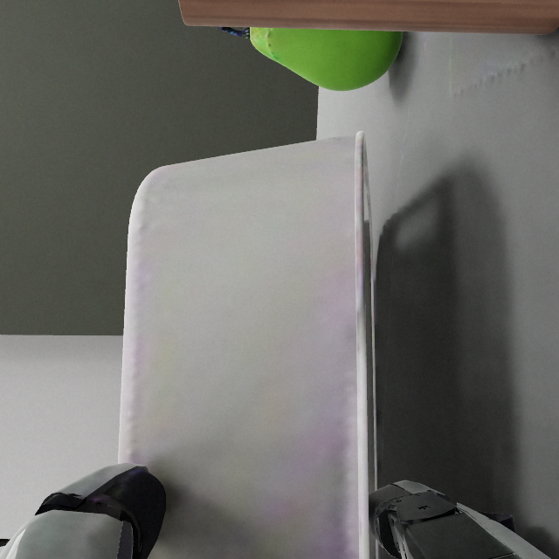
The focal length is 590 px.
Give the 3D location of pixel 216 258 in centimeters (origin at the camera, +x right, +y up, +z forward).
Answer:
(-2.2, 0.7, 20.6)

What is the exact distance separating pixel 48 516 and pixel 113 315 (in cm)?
178.7

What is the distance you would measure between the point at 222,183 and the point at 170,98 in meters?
1.483

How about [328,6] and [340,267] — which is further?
[340,267]

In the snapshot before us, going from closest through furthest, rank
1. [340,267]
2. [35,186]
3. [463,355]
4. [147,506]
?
[147,506] → [340,267] → [463,355] → [35,186]

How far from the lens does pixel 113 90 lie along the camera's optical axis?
1585 millimetres

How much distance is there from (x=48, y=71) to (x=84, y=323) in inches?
29.86

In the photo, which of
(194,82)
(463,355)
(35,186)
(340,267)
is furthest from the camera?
(35,186)

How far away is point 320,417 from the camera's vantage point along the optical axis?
0.186 metres

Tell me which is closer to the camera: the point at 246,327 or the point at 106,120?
the point at 246,327

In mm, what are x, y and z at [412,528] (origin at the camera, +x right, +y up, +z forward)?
(34, -63, 148)

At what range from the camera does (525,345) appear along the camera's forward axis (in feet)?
0.562

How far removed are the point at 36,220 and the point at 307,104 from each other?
2.808 feet

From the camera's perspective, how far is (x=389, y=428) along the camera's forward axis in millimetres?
346

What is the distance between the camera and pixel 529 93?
0.170m

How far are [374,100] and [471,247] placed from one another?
217 millimetres

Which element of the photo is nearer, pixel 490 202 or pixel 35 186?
pixel 490 202

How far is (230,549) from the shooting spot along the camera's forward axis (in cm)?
18.9

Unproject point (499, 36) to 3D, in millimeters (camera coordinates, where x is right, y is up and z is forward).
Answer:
(72, 80, 193)

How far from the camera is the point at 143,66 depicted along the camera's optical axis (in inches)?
61.53

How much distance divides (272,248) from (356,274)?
31 millimetres

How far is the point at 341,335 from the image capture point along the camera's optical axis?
0.188 m

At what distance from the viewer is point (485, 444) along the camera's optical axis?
7.90 inches
